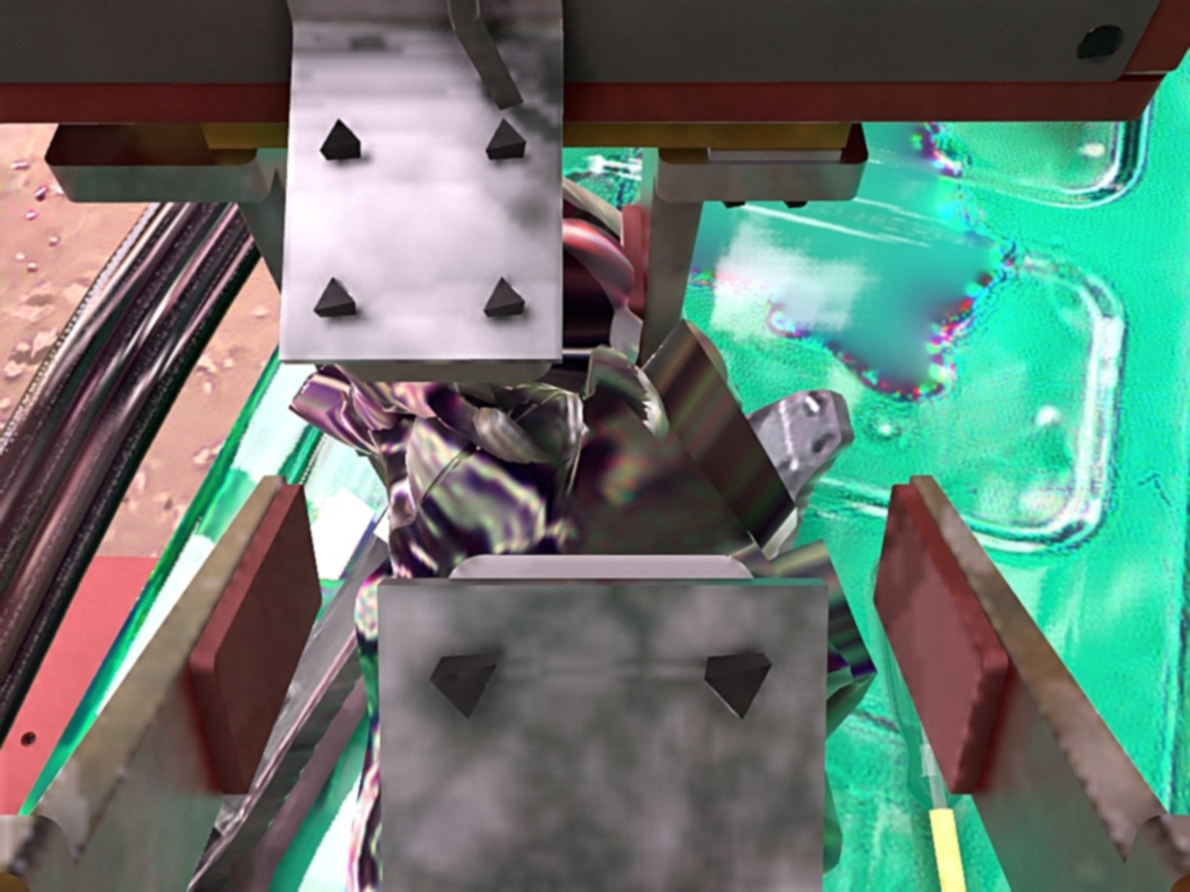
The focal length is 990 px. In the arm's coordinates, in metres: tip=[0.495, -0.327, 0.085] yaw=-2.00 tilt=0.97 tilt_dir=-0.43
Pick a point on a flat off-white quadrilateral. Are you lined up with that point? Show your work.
Flat off-white quadrilateral: at (350, 515)
Going straight down, the gripper lands at: (596, 579)
Gap right in the picture: about -0.087 m
Gap up in the picture: about 0.080 m
Picture right, in the arm's axes = (cos(yaw), sin(yaw)) = (cos(-2.00), sin(-2.00)) = (-0.416, -0.909)
Picture up, in the arm's axes = (-sin(yaw), cos(yaw)) = (0.909, -0.416)
Move = gap right * picture right + gap up * picture up = -0.087 * (-0.416, -0.909) + 0.080 * (0.909, -0.416) = (0.109, 0.046) m
Target = tip + move = (0.495, -0.327) + (0.109, 0.046) = (0.604, -0.281) m
Length of the move = sqrt(0.109^2 + 0.046^2) = 0.118 m
Lined up (within 0.02 m)? 0.118 >= 0.02, so no
